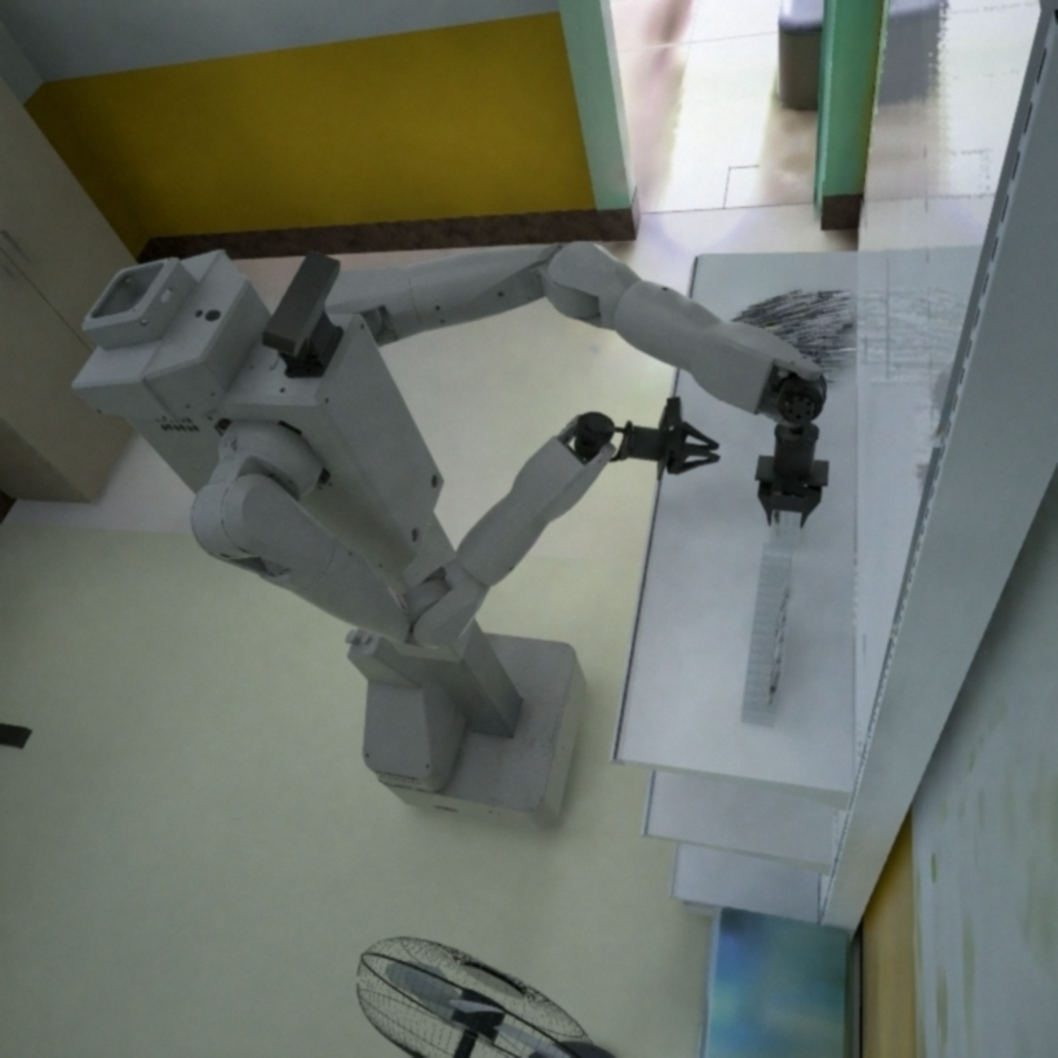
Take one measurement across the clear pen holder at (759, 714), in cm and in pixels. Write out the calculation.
Physical size ≈ 30.7 cm
Opposite edges: (757, 724), (777, 544)
Apparent size = √((777 − 757)² + (724 − 544)²) = 181 px
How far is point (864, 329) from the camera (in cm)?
152.5
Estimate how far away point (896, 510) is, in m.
0.85
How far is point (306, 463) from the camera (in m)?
1.28
